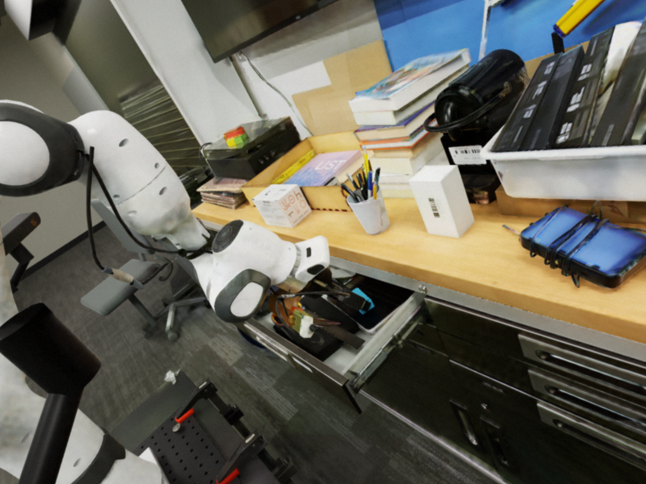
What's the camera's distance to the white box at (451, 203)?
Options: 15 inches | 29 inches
29 inches
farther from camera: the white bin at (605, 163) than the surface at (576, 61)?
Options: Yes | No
No
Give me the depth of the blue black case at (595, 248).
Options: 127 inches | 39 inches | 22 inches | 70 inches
22 inches
